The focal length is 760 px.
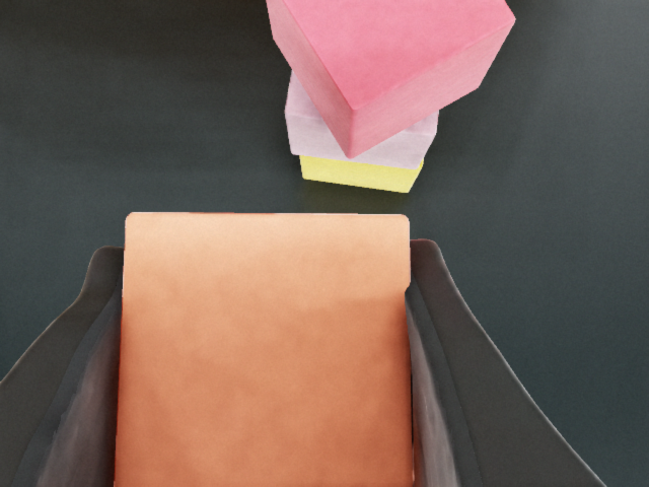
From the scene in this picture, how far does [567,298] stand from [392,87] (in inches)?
5.04

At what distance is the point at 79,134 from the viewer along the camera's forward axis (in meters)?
0.24

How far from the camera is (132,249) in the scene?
91 millimetres

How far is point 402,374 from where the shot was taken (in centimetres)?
8.9

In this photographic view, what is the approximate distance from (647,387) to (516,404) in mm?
182

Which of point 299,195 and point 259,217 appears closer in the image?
point 259,217

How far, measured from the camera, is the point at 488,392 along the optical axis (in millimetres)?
77

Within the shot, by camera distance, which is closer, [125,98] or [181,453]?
[181,453]

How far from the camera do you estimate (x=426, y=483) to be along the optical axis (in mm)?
86

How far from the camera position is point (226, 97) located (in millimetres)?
248

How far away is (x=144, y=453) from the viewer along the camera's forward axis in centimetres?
8.7

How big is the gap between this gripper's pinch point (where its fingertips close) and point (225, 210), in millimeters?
140

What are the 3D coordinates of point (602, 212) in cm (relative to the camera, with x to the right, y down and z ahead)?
(8.9, -1.0, 24.3)

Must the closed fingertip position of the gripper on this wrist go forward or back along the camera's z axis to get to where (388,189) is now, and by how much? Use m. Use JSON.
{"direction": "forward", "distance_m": 0.135}

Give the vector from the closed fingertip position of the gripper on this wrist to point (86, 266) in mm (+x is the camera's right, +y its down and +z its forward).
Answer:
(-68, 0, 134)

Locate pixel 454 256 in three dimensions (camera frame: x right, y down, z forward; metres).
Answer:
(0.041, 0.004, 0.241)

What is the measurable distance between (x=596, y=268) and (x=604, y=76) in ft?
0.21

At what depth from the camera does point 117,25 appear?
0.822 feet

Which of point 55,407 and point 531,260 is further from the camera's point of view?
point 531,260

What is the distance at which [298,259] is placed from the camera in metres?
0.09

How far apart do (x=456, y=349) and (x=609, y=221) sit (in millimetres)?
180

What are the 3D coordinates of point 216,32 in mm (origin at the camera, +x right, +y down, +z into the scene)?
(-36, -69, 251)

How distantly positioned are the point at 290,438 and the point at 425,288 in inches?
0.93

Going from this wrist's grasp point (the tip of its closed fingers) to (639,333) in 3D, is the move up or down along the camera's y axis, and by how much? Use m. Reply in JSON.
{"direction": "down", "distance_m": 0.021}

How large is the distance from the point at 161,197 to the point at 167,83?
0.124 ft
